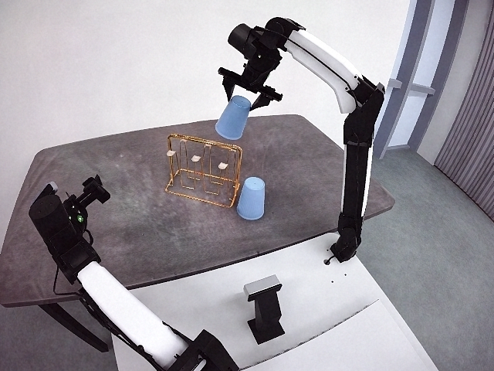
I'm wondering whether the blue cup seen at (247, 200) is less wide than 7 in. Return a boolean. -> true
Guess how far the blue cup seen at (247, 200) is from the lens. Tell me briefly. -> Maybe 27.7 in.
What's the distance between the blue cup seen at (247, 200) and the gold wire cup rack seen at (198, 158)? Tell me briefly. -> approx 7.2 in
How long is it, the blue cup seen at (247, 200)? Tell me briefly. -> It comes to about 5.0 in.
